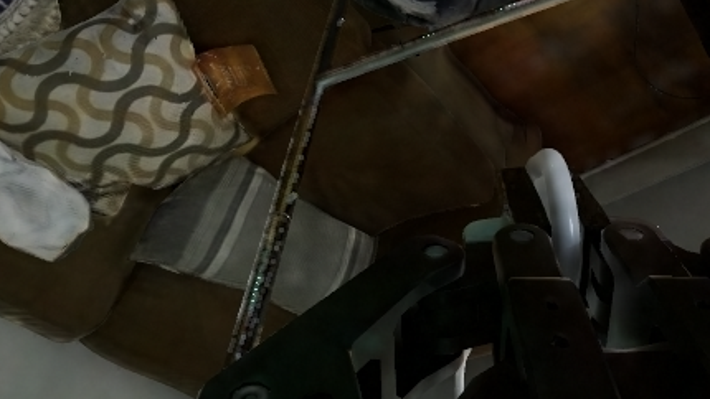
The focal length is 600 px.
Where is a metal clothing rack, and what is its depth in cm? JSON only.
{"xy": [269, 256], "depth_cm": 59.5}
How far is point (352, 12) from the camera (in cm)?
130.3
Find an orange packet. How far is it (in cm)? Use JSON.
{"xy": [228, 83], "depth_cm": 127.2}
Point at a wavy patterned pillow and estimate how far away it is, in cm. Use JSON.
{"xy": [127, 65], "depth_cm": 113.5}
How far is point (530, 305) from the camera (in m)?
0.09
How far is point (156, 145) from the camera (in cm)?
122.1
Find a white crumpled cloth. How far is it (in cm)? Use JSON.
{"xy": [30, 198], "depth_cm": 119.4}
